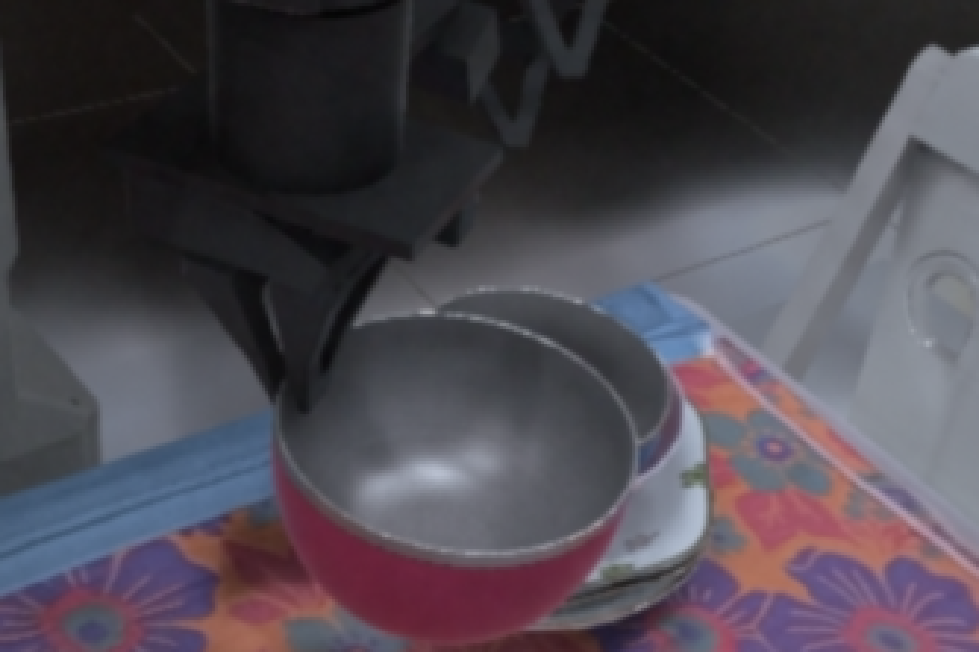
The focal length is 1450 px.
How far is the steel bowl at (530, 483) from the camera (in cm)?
49.3
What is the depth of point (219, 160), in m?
0.43
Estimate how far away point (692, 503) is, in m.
0.69
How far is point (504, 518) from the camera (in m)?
0.53
